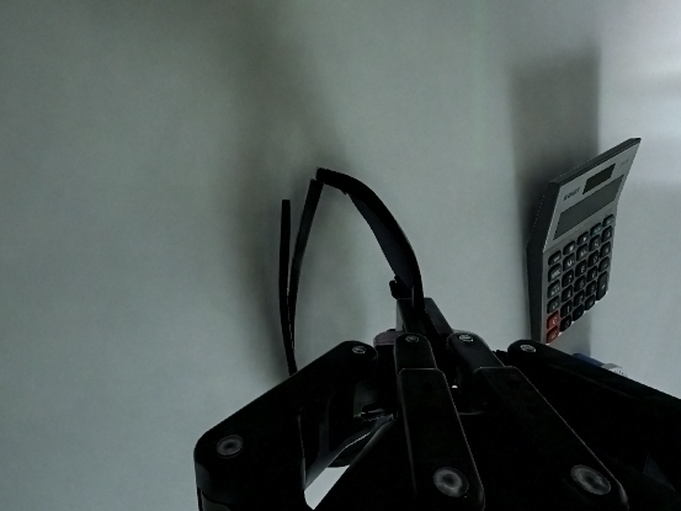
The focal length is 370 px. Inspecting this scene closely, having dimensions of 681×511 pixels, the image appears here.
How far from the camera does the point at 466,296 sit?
23.4 centimetres

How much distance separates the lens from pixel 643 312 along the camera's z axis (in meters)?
0.397

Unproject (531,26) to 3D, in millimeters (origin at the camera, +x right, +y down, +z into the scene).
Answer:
(113, -135, 206)

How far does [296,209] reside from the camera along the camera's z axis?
16.1cm

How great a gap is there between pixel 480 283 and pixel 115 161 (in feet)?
0.683

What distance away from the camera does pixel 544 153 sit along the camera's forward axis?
0.790ft

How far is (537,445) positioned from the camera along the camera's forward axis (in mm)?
73

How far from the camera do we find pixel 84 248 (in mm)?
127

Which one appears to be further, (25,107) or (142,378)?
(142,378)

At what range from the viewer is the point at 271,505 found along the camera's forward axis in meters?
0.075

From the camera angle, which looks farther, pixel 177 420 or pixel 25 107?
pixel 177 420

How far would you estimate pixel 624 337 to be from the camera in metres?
0.386

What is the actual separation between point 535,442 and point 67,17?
16.5 cm

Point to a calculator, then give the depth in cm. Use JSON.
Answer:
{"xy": [579, 221], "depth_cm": 25.1}

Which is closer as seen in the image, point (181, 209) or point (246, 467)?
point (246, 467)

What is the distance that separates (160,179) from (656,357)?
1.925ft

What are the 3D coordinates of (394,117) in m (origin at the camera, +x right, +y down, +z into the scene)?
(0.027, -0.067, 0.175)

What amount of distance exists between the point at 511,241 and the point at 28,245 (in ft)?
0.813
